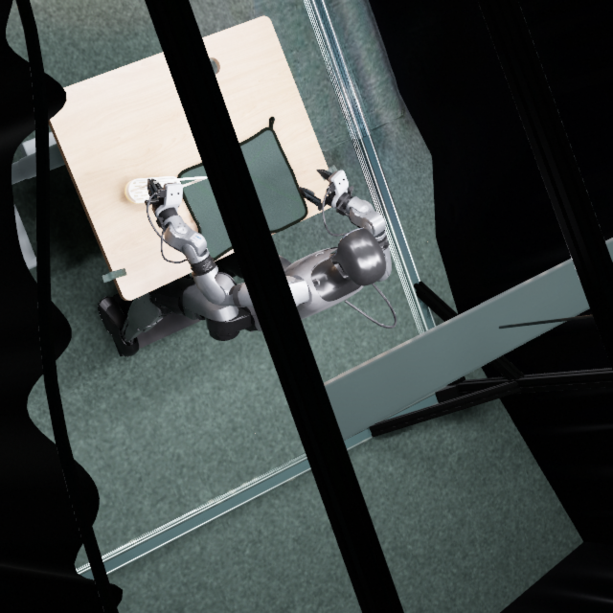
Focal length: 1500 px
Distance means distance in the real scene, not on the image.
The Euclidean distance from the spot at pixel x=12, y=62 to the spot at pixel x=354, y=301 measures 11 ft.
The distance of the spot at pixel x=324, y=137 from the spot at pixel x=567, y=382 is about 4 ft.
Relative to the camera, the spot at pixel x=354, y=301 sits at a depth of 17 ft.
